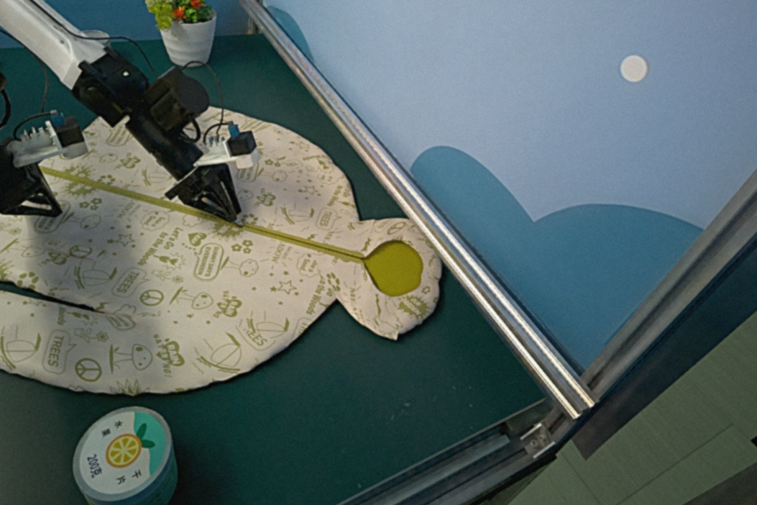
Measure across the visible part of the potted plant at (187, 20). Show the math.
True size ≈ 13.6 cm
Opposite edges: (161, 33), (213, 9)
Apparent size = sqrt((213 - 161)^2 + (33 - 9)^2) = 57 px
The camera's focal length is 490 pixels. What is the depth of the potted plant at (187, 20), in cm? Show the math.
Distance = focal length * true size / apparent size = 490 * 13.6 / 57 = 116.9 cm
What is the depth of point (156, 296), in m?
0.66
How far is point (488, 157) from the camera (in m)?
0.68
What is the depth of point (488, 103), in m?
0.66
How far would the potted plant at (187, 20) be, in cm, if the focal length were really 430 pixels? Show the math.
Distance = focal length * true size / apparent size = 430 * 13.6 / 57 = 102.6 cm
